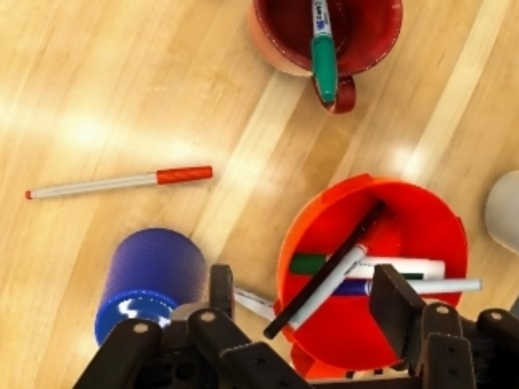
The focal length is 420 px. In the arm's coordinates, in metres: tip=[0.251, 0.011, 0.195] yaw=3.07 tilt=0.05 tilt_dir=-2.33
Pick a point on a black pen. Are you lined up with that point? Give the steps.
Black pen: pixel (341, 254)
Going straight down, the gripper lands at: (254, 193)
Offset right in the image ≈ 0.056 m
Offset up in the image ≈ -0.030 m
Image right, in the arm's axes = (cos(yaw), sin(yaw)) = (cos(3.07), sin(3.07)) = (-0.997, 0.072)
Image up, in the arm's axes = (-sin(yaw), cos(yaw)) = (-0.072, -0.997)
Move = offset right · image right + offset up · image up = 0.056 · (-0.997, 0.072) + (-0.030) · (-0.072, -0.997) = (-0.054, 0.034) m
New position = tip + move = (0.251, 0.011) + (-0.054, 0.034) = (0.197, 0.045) m
Length of the move = √((-0.054)² + 0.034²) = 0.064 m
Lined up (within 0.02 m)? 0.064 ≥ 0.02, so no
